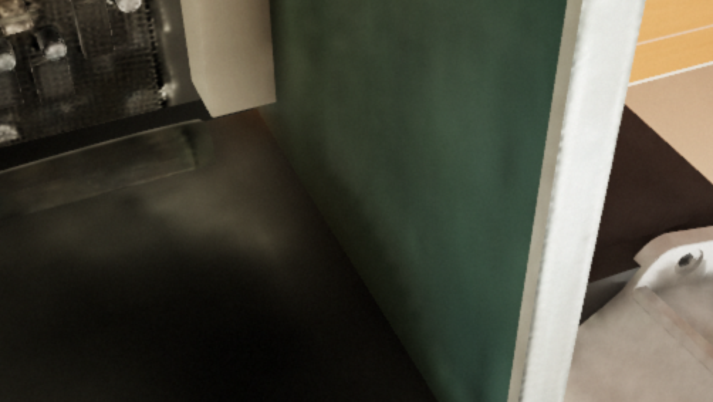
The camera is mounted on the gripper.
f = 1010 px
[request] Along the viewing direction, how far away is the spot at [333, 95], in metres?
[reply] About 0.243 metres from the camera.
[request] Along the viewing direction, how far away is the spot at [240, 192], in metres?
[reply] About 0.288 metres from the camera.
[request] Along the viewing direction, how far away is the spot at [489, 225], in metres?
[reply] About 0.180 metres from the camera.
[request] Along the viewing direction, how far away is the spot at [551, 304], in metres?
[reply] About 0.158 metres from the camera.
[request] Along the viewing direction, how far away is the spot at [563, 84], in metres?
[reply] About 0.131 metres from the camera.
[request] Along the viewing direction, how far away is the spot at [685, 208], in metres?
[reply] About 0.535 metres from the camera.
